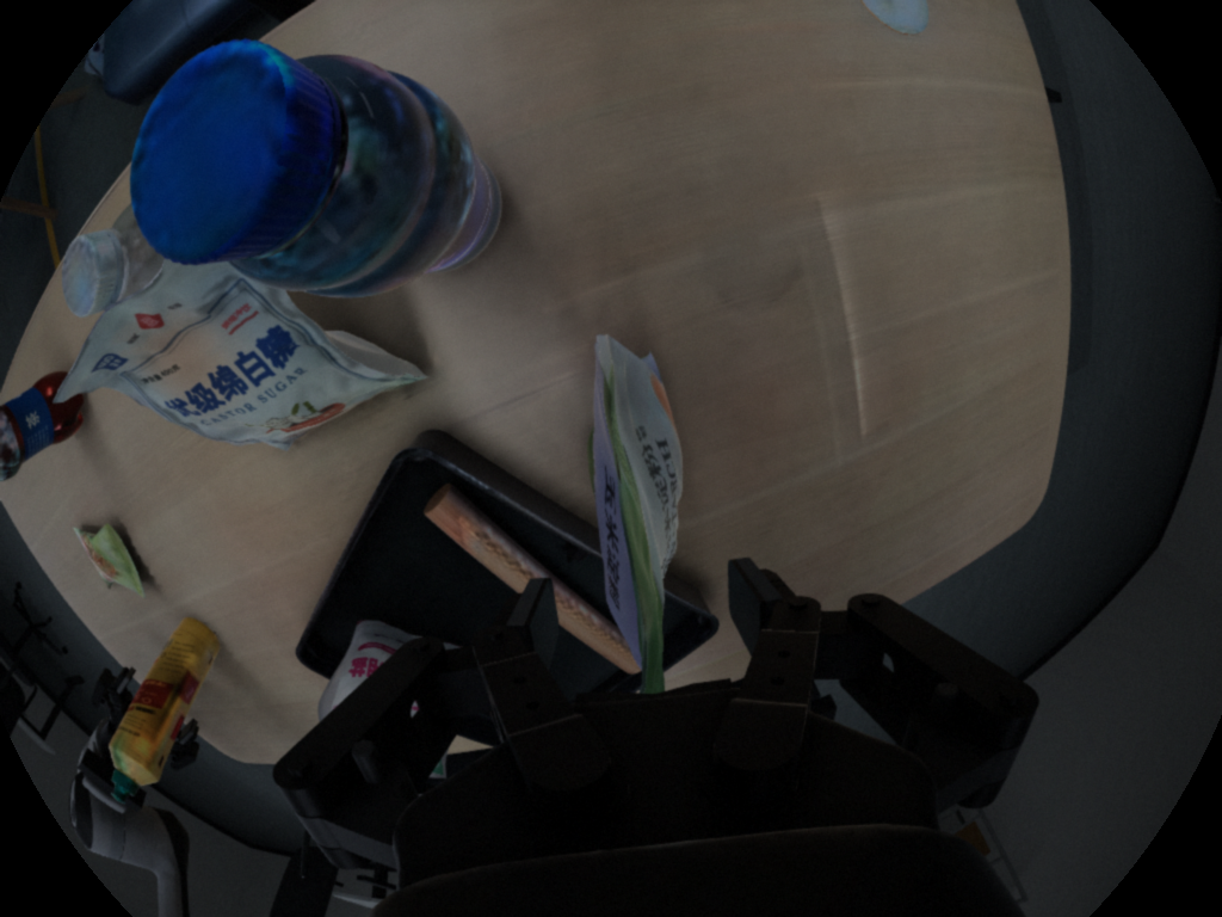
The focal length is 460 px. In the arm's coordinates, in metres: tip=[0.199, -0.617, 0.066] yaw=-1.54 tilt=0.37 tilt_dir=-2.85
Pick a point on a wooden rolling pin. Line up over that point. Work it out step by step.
Wooden rolling pin: pixel (456, 514)
Going straight down, the gripper lands at: (640, 587)
Error right in the image ≈ -0.099 m
Error up in the image ≈ -0.039 m (as if seen from straight overhead; perspective puts the point's pixel above the landing spot)
Image right, in the arm's axes = (cos(yaw), sin(yaw)) = (cos(-1.54), sin(-1.54)) = (0.031, -1.000)
Image up, in the arm's axes = (-sin(yaw), cos(yaw)) = (1.000, 0.031)
Move = error right × image right + error up × image up = -0.099 × (0.031, -1.000) + (-0.039) × (1.000, 0.031) = (-0.042, 0.098) m
Target = tip + move = (0.199, -0.617) + (-0.042, 0.098) = (0.157, -0.519) m
Length of the move = √((-0.042)² + 0.098²) = 0.107 m
Already lined up (within 0.02 m)? 0.107 ≥ 0.02, so no
